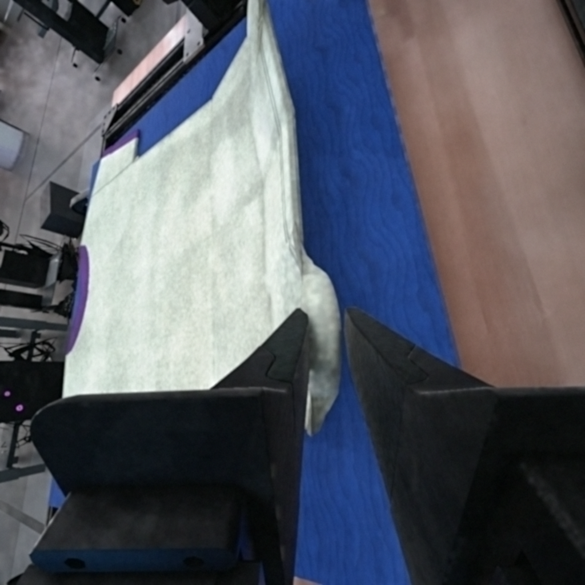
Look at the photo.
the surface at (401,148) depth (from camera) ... 19.1 cm
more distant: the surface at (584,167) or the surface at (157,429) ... The surface at (584,167)
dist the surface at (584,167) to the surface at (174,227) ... 33.7 cm
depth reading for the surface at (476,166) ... 24.3 cm
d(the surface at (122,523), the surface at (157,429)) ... 1.2 cm
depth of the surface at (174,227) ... 31.5 cm
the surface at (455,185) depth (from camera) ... 24.9 cm
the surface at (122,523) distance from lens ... 3.7 cm
